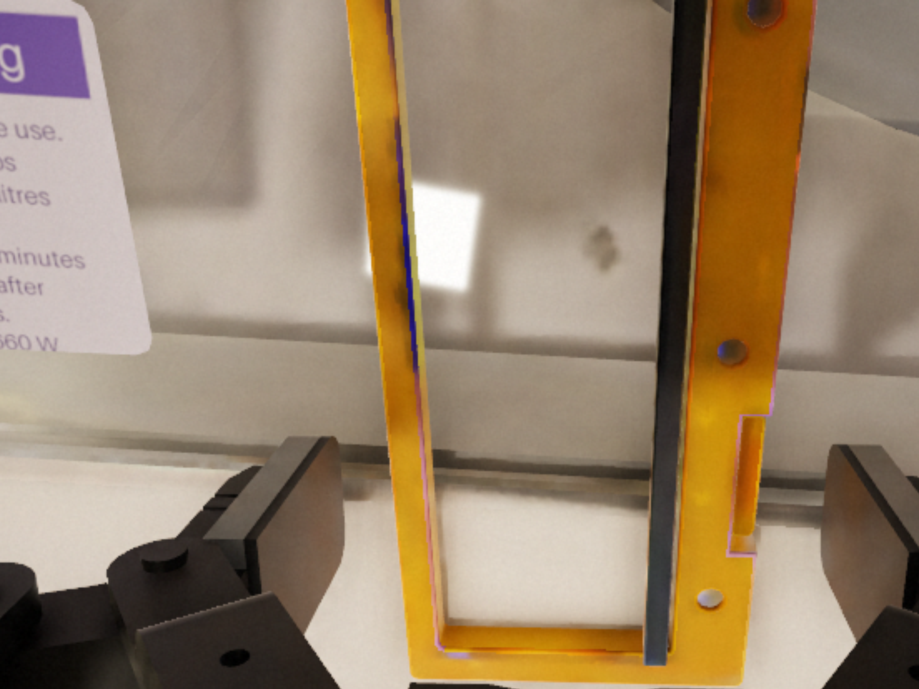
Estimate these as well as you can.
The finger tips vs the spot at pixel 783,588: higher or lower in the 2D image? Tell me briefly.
In the 2D image, the finger tips appear higher than the spot at pixel 783,588.
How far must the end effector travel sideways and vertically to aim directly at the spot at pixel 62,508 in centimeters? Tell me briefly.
About 9.0cm left and 0.8cm down.
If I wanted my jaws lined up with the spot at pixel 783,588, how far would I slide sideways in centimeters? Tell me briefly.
For the spot at pixel 783,588: 3.6cm right.
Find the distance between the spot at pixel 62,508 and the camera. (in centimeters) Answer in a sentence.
It's 16.3cm away.
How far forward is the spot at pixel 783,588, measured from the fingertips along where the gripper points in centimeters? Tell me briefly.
About 0.8cm, forward only.
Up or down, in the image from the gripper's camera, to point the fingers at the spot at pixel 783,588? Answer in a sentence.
Go down to aim at the spot at pixel 783,588.
